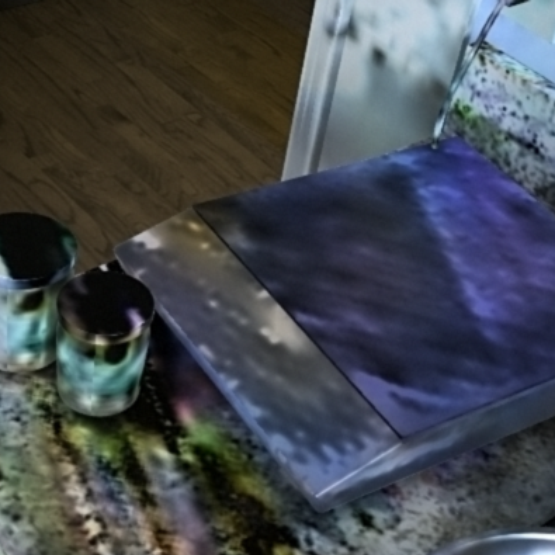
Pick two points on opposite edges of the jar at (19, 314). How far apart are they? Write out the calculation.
Actual size ≈ 11.9 cm
Opposite edges: (19, 212), (19, 372)
Size in pixels = 372 - 212 = 160 px
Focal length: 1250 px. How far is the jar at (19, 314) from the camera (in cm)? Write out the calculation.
Distance from the camera = focal length × actual size / size in pixels = 1250 × 11.9 / 160 = 93.0 cm
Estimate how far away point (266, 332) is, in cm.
93.2
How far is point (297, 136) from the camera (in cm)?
144.3
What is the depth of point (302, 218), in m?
1.030
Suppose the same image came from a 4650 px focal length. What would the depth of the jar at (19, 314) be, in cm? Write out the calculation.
Distance from the camera = focal length × actual size / size in pixels = 4650 × 11.9 / 160 = 345.8 cm
